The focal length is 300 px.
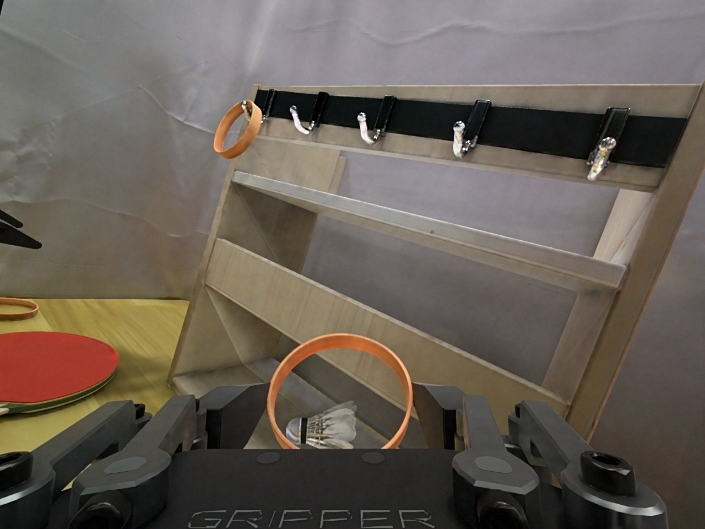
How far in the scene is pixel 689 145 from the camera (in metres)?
0.159

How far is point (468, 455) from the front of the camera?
4.5 cm

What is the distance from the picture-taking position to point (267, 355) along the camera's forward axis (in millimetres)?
517

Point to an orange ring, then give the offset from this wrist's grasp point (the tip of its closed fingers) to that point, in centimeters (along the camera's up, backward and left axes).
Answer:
[334,339], offset (2.0, -1.9, 0.4)

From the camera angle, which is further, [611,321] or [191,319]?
[191,319]

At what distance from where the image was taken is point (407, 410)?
0.133 meters

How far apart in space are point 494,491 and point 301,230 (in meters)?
0.472

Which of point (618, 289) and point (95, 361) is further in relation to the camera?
point (95, 361)

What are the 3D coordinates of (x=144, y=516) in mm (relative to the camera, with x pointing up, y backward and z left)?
(-33, -39, 27)

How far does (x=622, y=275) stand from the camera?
6.67 inches

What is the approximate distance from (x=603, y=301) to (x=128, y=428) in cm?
24.7

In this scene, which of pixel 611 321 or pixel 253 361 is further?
pixel 253 361

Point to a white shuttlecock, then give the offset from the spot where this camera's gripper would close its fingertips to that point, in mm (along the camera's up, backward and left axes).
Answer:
(339,420), offset (-113, -183, 8)

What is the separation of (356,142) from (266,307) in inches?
7.41

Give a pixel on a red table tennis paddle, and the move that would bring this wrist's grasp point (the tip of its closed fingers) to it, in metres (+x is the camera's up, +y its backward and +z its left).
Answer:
[27,389], offset (-0.062, -0.144, 0.316)

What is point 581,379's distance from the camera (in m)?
0.172

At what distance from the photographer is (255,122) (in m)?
0.300

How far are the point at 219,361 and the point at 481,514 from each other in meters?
0.468

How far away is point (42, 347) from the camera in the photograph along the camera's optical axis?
1.186ft

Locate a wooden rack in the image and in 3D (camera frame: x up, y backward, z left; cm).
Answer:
[264,285], at (-2.3, -31.9, 9.5)

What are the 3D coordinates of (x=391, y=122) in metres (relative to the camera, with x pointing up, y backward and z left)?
(0.124, -0.258, -0.034)
